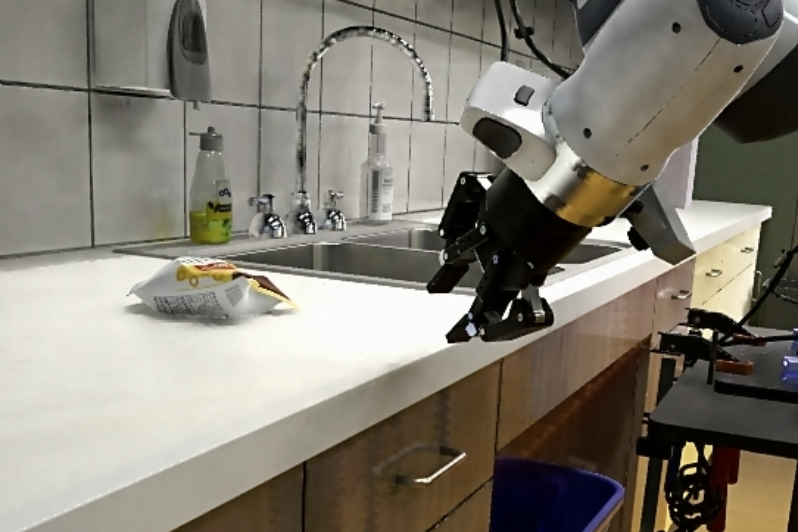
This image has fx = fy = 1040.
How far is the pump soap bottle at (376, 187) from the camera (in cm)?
189.7
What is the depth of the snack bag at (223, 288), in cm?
97.6
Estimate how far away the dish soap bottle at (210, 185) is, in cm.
143.8
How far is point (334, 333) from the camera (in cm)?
92.3
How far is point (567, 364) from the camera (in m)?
1.425
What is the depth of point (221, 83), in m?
1.591
